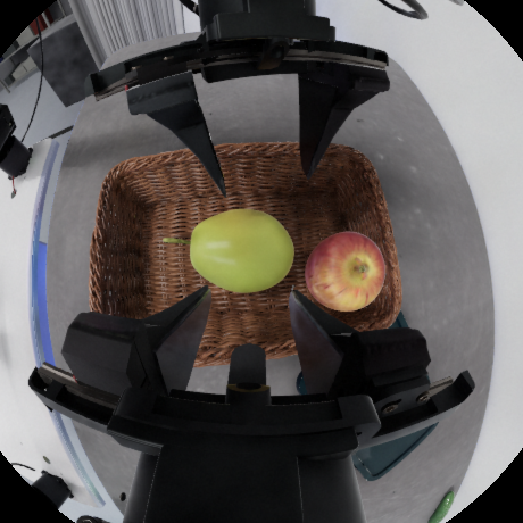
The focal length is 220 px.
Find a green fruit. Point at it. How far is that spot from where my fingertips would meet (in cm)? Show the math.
Where the fingertips would meet: at (250, 296), depth ≈ 13.5 cm
Green fruit: at (220, 258), depth ≈ 15.6 cm
Ahead = object depth − fingertip depth = 15.6 − 13.5 = 2.1 cm
Right of the fingertips ≈ -2.2 cm
Down from the fingertips ≈ -2.3 cm
Distance = √(ahead² + right² + down²) = √(2.1² + (-2.2)² + (-2.3)²) = 3.8 cm
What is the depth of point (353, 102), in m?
0.10
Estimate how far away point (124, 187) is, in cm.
19.7
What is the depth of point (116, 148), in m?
0.25
